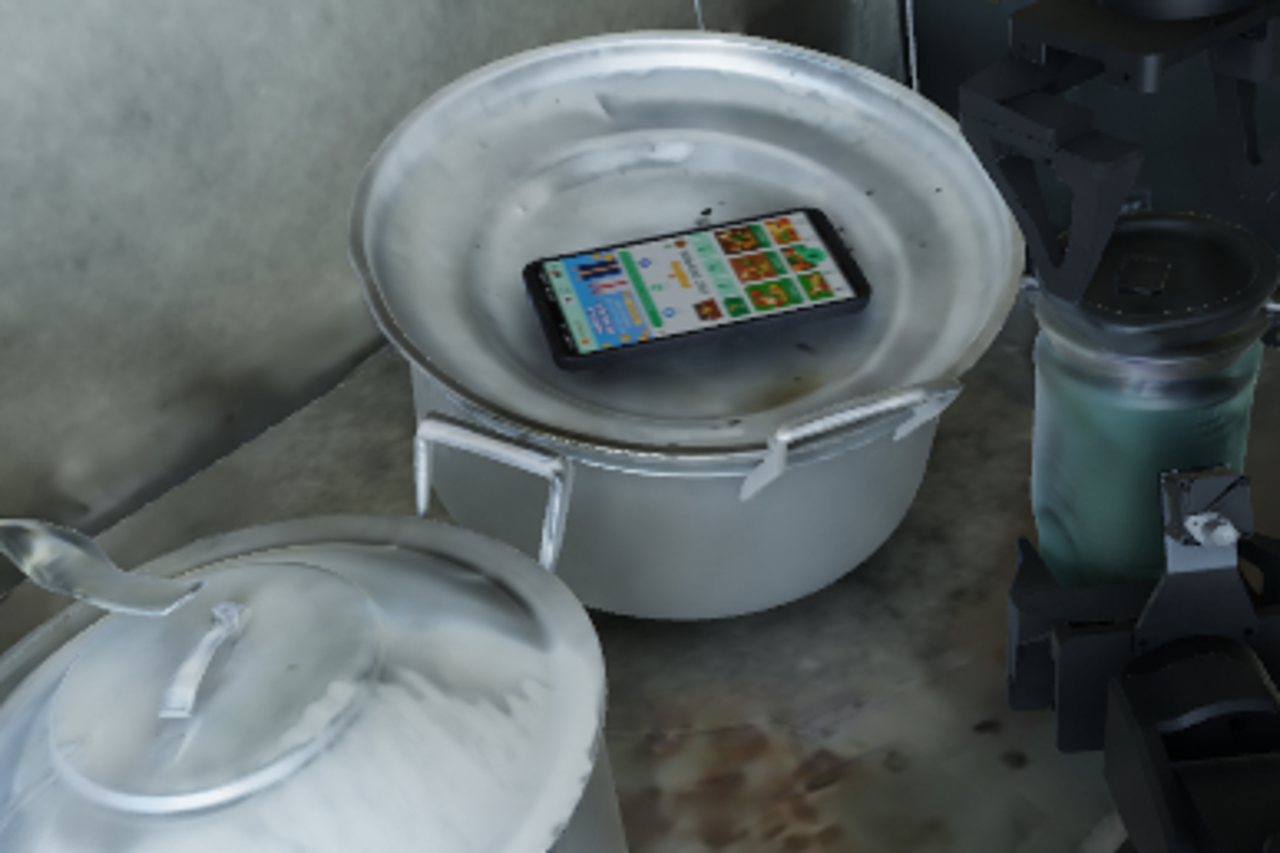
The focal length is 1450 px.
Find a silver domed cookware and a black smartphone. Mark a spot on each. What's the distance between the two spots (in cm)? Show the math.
Silver domed cookware: at (256, 814), depth ≈ 46.9 cm
Black smartphone: at (597, 315), depth ≈ 73.5 cm
Difference in the image plane ≈ 23.1 cm
Depth difference = 73.5 - 46.9 = 26.6 cm
Total distance = √(difference in the image plane² + depth difference²) = √(23.1² + 26.6²) = 35.2 cm
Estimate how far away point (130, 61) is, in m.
0.937
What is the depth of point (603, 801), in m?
0.534
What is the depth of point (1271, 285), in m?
0.541
